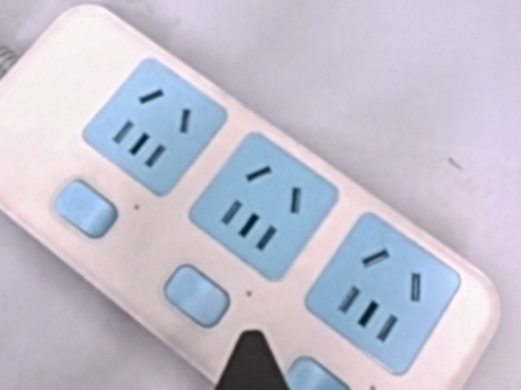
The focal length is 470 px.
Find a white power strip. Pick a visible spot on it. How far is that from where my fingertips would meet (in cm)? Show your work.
Where the fingertips would meet: pixel (251, 351), depth ≈ 10.4 cm
White power strip: pixel (366, 365), depth ≈ 13.0 cm
Ahead = object depth - fingertip depth = 13.0 - 10.4 = 2.6 cm
Right of the fingertips ≈ 3.1 cm
Down from the fingertips ≈ 1.4 cm
Total distance = √(ahead² + right² + down²) = √(2.6² + 3.1² + 1.4²) = 4.3 cm
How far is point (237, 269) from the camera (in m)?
0.136
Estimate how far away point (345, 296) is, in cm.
13.4
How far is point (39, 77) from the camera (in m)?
0.150
